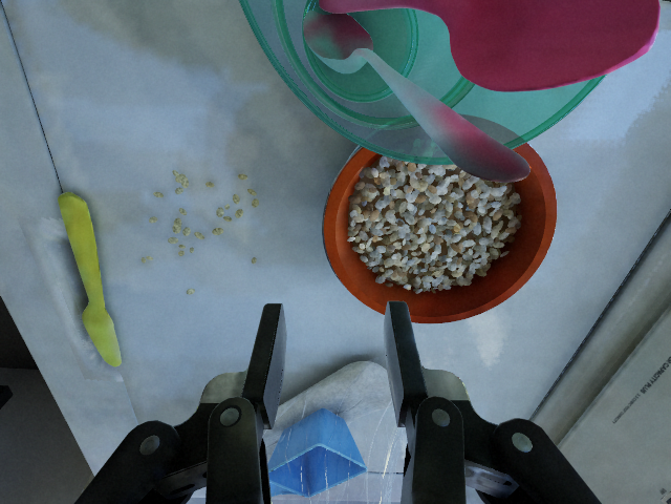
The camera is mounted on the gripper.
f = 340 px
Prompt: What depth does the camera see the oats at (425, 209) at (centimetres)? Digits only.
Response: 17.7

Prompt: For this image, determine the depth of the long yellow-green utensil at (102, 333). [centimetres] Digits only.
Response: 29.1

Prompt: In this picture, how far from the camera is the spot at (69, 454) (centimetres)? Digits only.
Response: 132.8

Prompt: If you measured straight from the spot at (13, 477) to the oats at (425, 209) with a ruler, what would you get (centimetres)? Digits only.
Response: 184.5

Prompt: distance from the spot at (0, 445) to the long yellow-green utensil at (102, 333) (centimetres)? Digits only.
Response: 167.6

